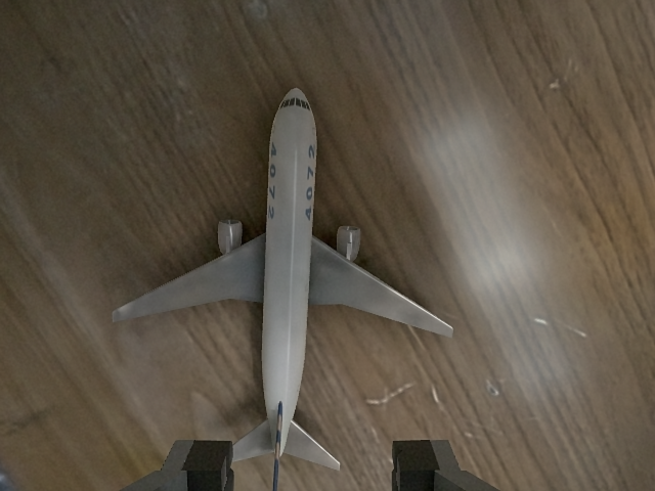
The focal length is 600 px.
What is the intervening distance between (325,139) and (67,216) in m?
0.10

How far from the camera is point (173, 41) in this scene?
217mm

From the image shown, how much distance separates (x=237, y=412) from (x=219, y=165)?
0.342 ft

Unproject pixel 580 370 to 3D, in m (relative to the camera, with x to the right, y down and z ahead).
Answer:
(0.107, 0.053, 0.254)

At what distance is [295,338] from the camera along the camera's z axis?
22.3cm

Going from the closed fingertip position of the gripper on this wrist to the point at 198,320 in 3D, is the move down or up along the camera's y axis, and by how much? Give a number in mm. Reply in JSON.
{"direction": "up", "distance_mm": 28}

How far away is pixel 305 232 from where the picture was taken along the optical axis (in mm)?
214

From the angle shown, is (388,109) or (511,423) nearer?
(388,109)

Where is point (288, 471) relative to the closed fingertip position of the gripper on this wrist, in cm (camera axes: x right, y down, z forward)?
(-1.3, 4.0, 9.9)

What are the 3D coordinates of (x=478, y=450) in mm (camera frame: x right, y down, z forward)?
(66, 89, 262)

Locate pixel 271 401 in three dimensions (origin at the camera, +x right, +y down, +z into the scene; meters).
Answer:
(-0.021, 0.059, 0.229)

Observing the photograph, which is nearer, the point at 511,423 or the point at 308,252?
the point at 308,252

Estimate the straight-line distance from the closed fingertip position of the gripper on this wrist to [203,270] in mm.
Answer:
89

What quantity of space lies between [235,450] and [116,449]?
0.192 ft

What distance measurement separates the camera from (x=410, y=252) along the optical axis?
23.9cm

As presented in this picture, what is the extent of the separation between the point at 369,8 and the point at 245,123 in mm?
61

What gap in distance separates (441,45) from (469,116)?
2.8 cm

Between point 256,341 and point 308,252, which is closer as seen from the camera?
point 308,252

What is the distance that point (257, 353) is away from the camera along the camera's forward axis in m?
0.25

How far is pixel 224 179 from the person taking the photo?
230 millimetres

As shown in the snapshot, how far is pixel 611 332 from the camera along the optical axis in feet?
0.82

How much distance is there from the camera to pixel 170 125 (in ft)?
0.74

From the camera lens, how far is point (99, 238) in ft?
0.77

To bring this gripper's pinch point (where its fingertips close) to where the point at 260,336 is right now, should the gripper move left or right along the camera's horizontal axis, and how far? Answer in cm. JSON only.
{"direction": "left", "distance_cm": 2.3}

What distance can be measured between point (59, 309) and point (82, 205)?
44mm
